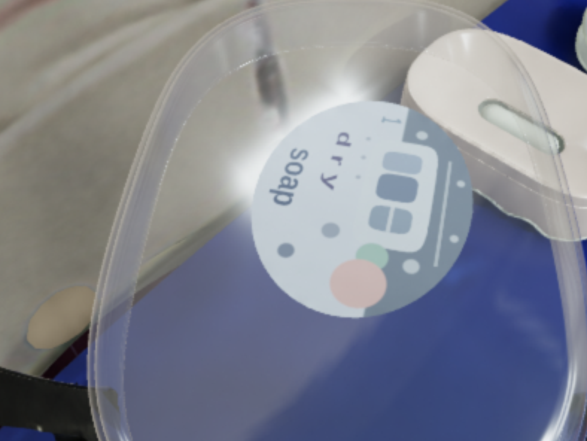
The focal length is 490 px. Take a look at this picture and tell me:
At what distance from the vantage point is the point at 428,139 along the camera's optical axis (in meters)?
0.087

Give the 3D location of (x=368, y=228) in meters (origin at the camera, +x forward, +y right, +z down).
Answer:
(0.079, 0.012, 0.001)

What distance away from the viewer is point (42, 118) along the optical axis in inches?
5.81

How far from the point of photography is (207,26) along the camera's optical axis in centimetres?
16.9

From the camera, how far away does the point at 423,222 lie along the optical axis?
78 millimetres

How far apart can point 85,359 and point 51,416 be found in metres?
0.173

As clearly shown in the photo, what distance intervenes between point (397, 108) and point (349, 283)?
0.124 feet

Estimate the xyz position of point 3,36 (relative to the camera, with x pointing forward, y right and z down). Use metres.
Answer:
(0.120, -0.086, -0.050)

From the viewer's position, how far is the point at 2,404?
0.183 ft

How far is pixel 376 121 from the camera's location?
0.298 ft

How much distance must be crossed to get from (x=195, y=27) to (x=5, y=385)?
0.142 meters

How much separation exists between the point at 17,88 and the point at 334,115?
0.104 meters

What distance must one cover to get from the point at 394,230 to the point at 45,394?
6.1 centimetres

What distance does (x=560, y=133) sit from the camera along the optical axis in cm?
23.4

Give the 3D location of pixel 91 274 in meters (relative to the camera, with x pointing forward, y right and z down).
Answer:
(0.238, -0.103, 0.028)

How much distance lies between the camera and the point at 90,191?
0.191 m

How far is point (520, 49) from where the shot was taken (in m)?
0.248
